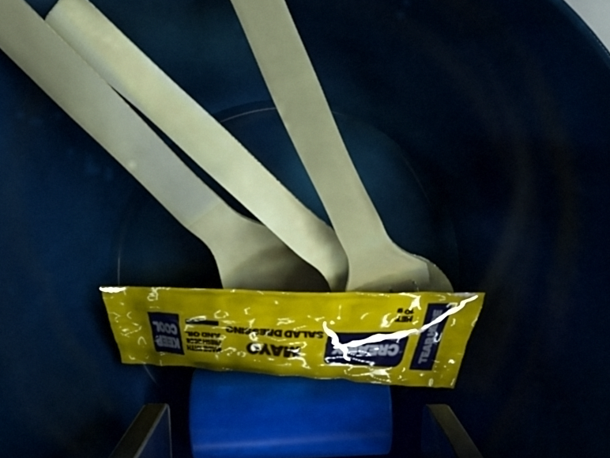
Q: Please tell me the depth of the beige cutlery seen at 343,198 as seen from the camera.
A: 127 mm.
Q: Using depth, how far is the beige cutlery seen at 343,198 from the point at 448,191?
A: 54 mm.
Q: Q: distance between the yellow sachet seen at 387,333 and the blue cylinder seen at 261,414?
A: 44 mm.
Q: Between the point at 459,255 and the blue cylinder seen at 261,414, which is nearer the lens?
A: The blue cylinder seen at 261,414.
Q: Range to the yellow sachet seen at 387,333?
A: 150 mm.
